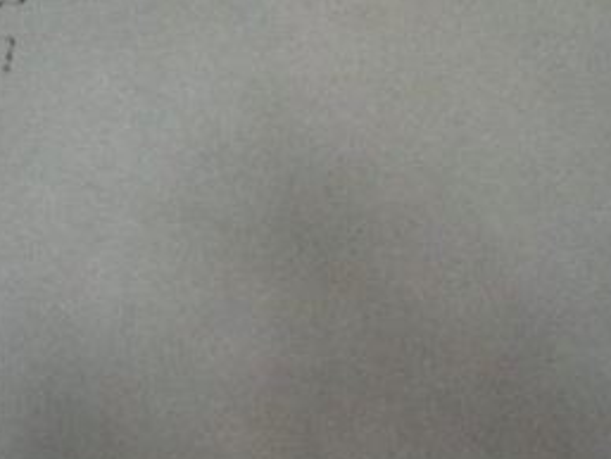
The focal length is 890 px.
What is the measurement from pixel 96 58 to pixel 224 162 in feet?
0.24

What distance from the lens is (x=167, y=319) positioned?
273 millimetres

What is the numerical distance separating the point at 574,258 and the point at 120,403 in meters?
0.15

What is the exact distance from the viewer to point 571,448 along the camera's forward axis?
25.7cm

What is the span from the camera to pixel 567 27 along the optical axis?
1.169 ft

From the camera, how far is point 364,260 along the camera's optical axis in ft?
0.95

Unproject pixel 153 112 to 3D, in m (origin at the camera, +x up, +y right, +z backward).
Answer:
(0.043, -0.056, -0.321)

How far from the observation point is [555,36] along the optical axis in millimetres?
353

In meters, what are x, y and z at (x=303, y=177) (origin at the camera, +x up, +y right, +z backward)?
(0.018, -0.001, -0.307)

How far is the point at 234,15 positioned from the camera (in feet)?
1.16

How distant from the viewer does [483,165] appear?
12.35 inches

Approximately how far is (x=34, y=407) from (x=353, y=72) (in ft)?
0.55

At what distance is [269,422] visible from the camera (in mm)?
257

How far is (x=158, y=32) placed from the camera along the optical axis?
345 millimetres

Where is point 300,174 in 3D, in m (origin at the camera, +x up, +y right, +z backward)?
(0.019, -0.002, -0.307)
